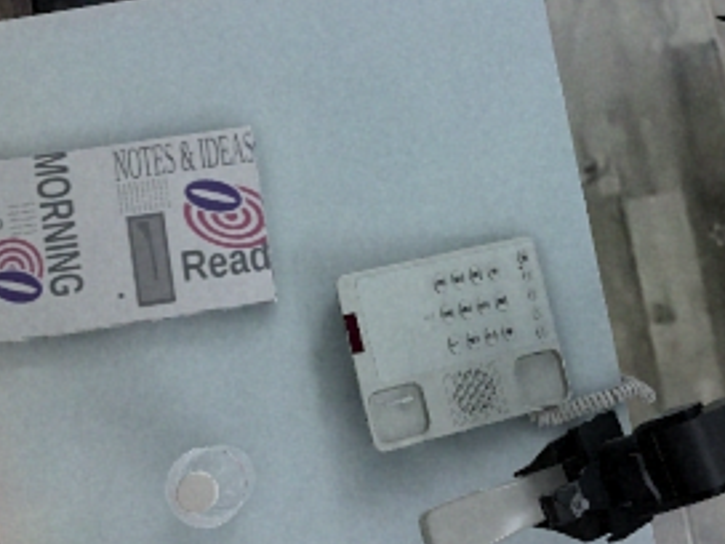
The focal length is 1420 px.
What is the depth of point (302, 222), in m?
1.375
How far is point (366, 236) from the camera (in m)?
1.378
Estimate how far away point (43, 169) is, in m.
1.327
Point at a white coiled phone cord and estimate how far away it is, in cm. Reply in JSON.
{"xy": [579, 406], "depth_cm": 136.9}
